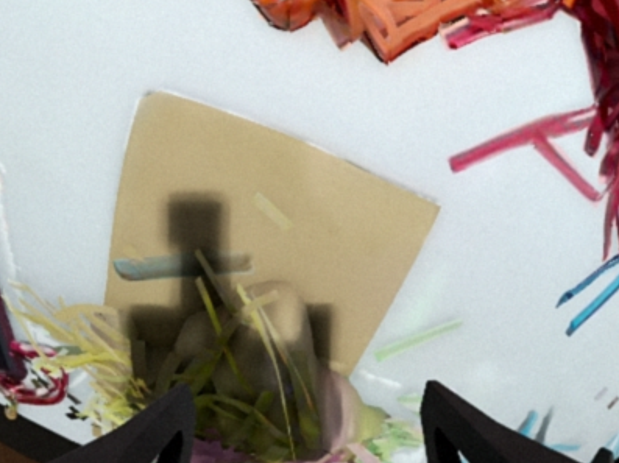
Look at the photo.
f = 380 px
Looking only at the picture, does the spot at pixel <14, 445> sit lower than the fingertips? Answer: yes
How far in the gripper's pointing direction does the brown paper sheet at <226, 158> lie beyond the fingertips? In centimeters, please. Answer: 10.9
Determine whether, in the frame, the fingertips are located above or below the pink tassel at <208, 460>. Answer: above
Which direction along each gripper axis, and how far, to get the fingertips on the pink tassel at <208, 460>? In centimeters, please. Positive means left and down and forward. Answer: 5.6, 10.2, 4.8
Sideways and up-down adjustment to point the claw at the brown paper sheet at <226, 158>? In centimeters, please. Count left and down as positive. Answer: 4.1, -5.5
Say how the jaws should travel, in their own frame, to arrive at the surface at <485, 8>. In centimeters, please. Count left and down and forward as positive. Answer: -9.3, -14.3, 10.8
